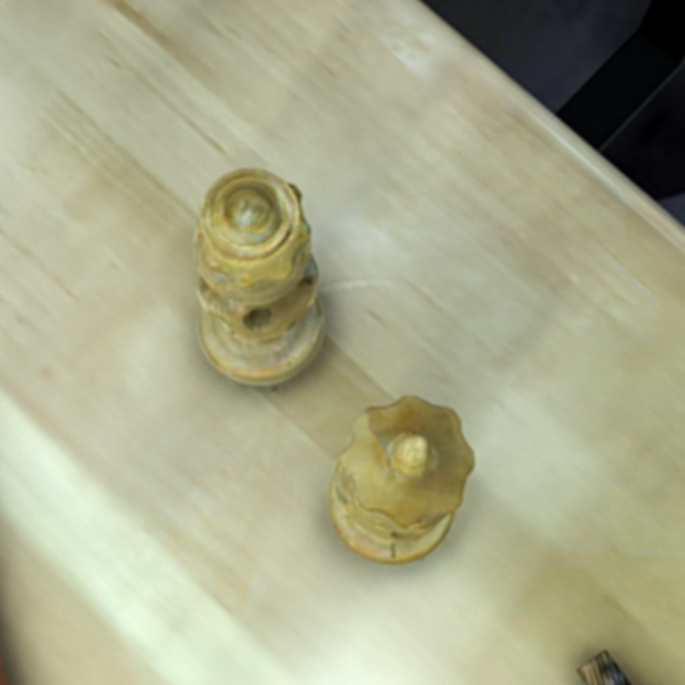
Say the depth of the point at 595,176. I need it in mm.
389
Say the depth of the point at 14,106. I need it in mm.
393
Say the depth of the point at 511,167. I need it in mm.
390
Say the depth of the point at 647,569. I need it in mm.
361
